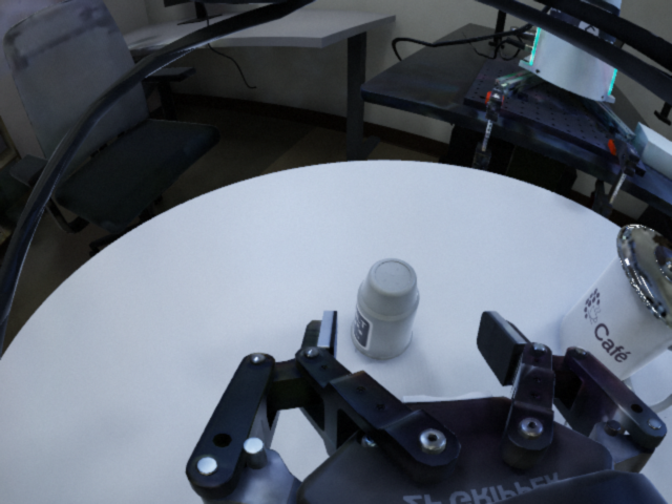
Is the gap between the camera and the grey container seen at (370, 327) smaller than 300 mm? yes
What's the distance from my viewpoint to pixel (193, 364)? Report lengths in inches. 8.6 in
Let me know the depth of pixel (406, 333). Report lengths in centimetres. 20.7 cm
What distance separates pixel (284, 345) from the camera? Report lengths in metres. 0.232 m
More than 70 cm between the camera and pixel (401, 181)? no
